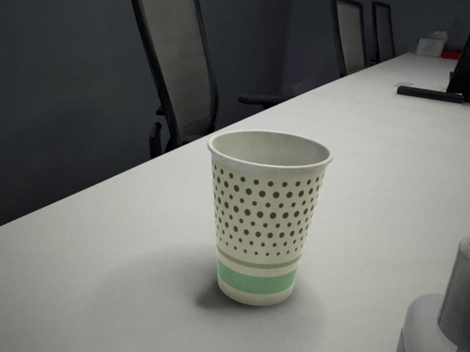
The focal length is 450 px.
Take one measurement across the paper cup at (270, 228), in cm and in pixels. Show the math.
True size ~ 13.3 cm
Edges: (270, 130), (270, 304)
Size in pixels = 304 - 130 = 174 px
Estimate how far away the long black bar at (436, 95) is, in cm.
118.9
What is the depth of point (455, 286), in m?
0.14
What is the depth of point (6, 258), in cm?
36.4
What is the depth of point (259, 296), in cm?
32.8
